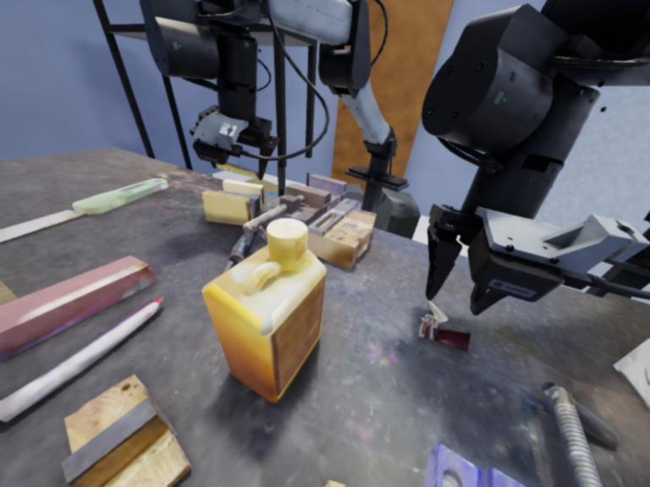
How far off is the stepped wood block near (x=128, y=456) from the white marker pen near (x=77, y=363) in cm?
11.2 cm
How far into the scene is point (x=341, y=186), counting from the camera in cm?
43.9 cm
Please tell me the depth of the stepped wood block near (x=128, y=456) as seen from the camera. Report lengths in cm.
14.4 cm
